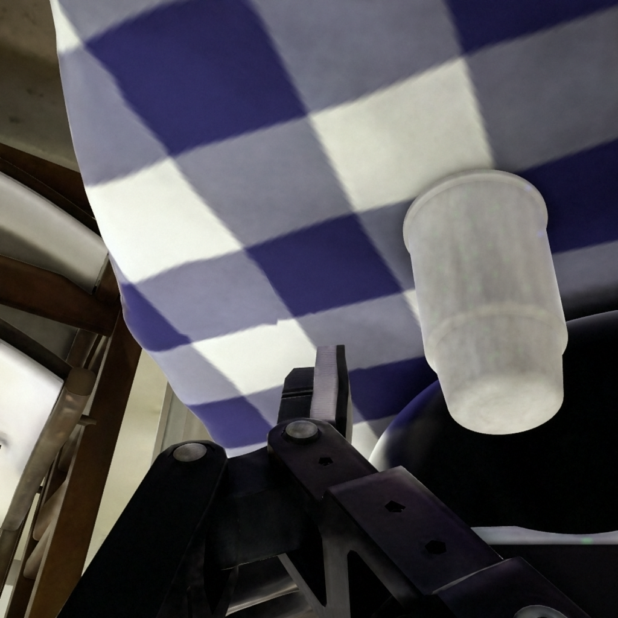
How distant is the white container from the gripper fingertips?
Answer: about 0.026 m
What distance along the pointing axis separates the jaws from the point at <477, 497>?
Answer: about 0.027 m
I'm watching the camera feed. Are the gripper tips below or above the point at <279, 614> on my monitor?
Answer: above
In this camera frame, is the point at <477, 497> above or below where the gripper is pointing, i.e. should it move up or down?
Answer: down
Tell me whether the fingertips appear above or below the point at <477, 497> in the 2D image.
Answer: above
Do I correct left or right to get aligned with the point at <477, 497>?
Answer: right
